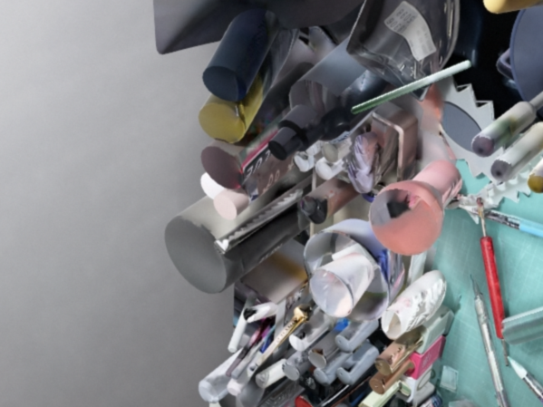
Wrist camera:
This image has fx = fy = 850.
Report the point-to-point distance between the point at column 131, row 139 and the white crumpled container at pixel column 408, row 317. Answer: 27.0 cm
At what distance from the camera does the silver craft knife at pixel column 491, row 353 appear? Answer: 67.4 cm
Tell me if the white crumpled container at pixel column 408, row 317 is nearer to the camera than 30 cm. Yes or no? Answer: no
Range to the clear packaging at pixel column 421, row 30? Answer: 53.2 cm
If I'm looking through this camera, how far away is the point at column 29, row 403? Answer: 74.6 cm
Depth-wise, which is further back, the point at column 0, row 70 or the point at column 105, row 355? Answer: the point at column 105, row 355
